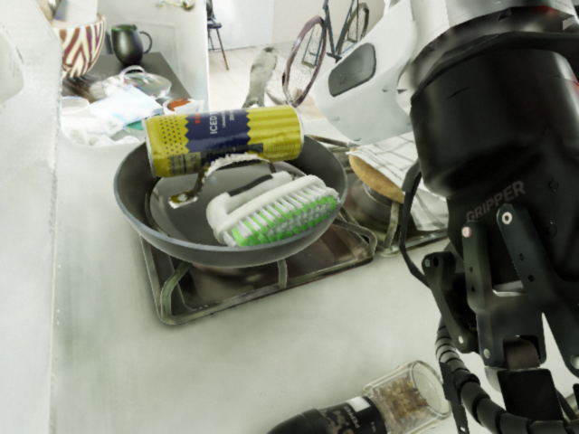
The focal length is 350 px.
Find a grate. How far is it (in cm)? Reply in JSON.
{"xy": [165, 301], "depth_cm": 26.9}
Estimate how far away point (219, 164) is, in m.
0.298
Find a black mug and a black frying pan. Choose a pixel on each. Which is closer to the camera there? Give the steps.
Black mug: at (123, 36), depth ≈ 113.5 cm
Black frying pan: at (134, 168), depth ≈ 32.6 cm
Depths: 32.6 < 113.5
Closer to the camera: black frying pan
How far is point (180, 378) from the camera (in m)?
0.248
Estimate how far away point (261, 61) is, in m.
0.459
